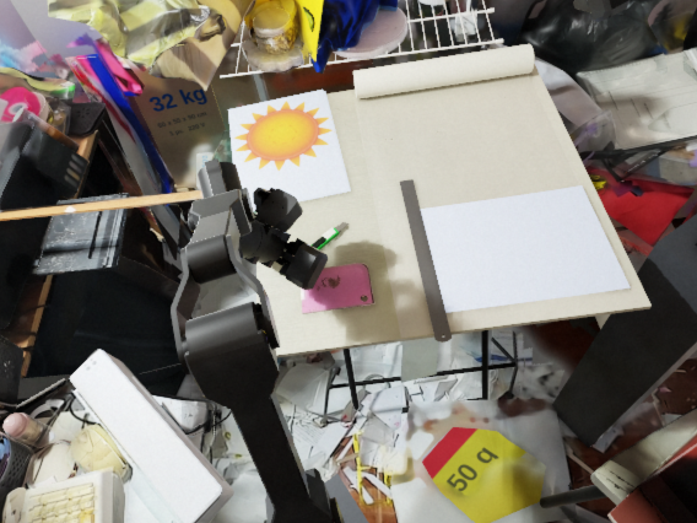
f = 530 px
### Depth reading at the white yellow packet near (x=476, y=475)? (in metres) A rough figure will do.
Approximately 1.4 m

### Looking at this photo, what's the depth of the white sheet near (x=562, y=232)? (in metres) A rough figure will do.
Approximately 0.9 m

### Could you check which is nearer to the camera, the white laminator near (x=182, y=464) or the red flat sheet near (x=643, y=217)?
The white laminator

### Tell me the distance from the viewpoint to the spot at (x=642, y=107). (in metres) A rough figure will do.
Approximately 1.4 m

